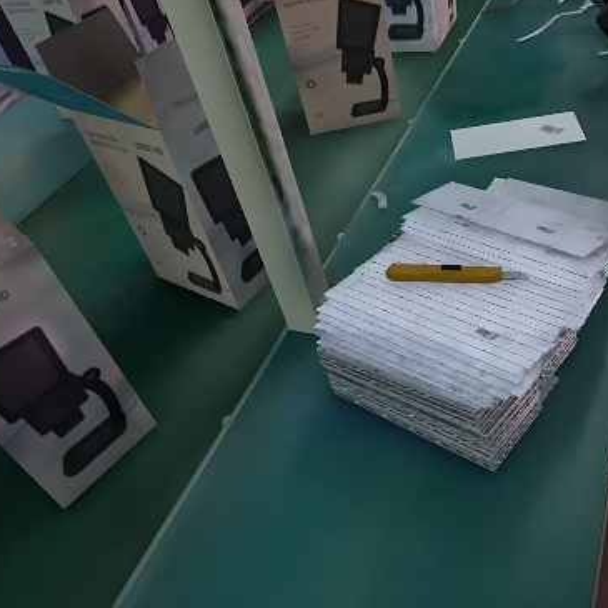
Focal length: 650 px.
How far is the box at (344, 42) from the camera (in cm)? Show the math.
Real size: about 14.5 cm
Opposite edges: (288, 52), (387, 35)
Size in pixels = sqrt((387 - 288)^2 + (52 - 35)^2) = 100 px
Depth = focal length * real size / size in pixels = 650 * 14.5 / 100 = 94.2 cm
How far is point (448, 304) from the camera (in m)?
0.565
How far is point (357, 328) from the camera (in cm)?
56.0
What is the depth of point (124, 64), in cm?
70.5
